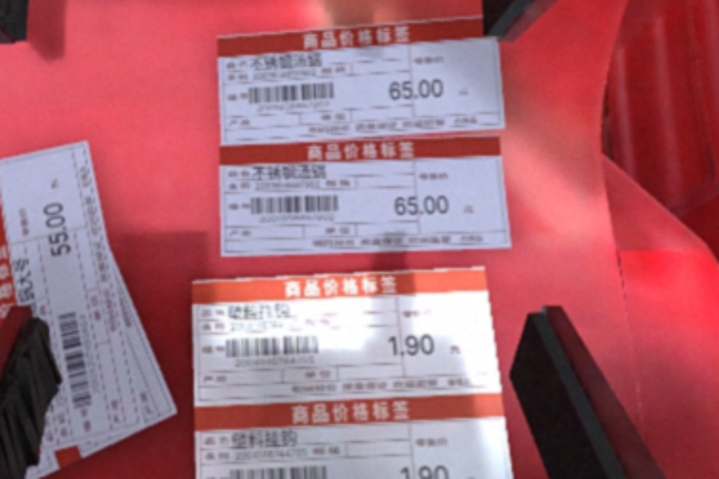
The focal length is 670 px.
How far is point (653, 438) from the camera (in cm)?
20.1
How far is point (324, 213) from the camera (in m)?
0.218
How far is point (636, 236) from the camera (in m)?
0.224
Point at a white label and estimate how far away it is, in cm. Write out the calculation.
Pixel: (368, 208)
Edge pixels: (220, 200), (505, 191)
Apparent span = sqrt((505 - 220)**2 + (200 - 191)**2) = 285 px
True span ~ 9.3 cm
Distance = focal length * true span / apparent span = 670 * 9.3 / 285 = 21.9 cm
